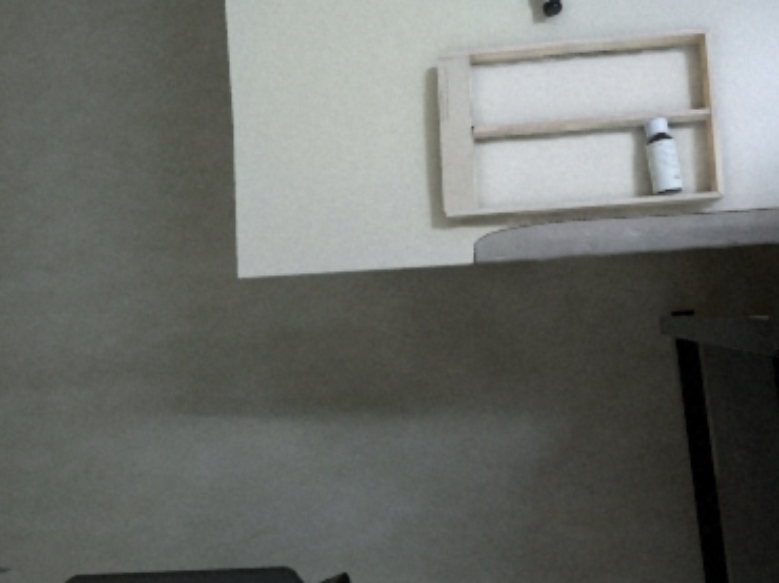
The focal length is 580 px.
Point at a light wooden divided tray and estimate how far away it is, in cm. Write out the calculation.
Position in the image: (512, 133)
Edges: (440, 136), (717, 114)
Size in the image = √((717 - 440)² + (136 - 114)²) = 278 px
Actual size ≈ 28.5 cm
Depth = focal length × actual size / size in the image = 580 × 28.5 / 278 = 59.5 cm
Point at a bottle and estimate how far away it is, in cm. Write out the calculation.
Position in the image: (668, 158)
Edges: (658, 133), (669, 195)
Size in the image = √((669 - 658)² + (195 - 133)²) = 63 px
Actual size ≈ 6.5 cm
Depth = focal length × actual size / size in the image = 580 × 6.5 / 63 = 59.8 cm
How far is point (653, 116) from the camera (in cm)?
59.9
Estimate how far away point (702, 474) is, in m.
1.08
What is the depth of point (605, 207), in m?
0.61
